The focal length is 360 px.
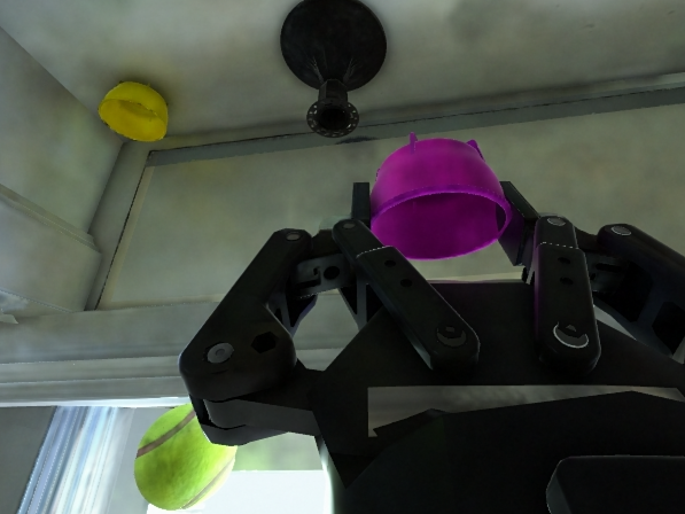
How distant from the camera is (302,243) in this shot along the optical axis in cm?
11.6

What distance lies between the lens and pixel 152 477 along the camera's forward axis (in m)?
0.25

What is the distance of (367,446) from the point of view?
0.216 ft

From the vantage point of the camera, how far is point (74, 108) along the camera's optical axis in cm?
38.4

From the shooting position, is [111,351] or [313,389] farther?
[111,351]

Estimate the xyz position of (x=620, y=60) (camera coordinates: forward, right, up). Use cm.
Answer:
(31.7, 27.2, 19.2)

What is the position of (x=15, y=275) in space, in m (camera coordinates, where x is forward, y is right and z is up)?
(0.301, -0.247, -0.011)

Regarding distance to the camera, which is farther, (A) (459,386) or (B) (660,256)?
(B) (660,256)

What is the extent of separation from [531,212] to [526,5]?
258mm

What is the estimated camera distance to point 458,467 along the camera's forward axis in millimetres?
42

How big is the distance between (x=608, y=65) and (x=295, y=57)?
304 mm

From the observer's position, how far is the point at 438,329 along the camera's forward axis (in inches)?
3.02

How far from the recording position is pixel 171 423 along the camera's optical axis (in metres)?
0.26

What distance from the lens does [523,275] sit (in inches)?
5.16

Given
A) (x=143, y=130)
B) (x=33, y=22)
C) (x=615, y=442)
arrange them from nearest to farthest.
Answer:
(x=615, y=442) < (x=33, y=22) < (x=143, y=130)

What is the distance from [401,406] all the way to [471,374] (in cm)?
1.6

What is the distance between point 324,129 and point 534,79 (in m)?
0.23
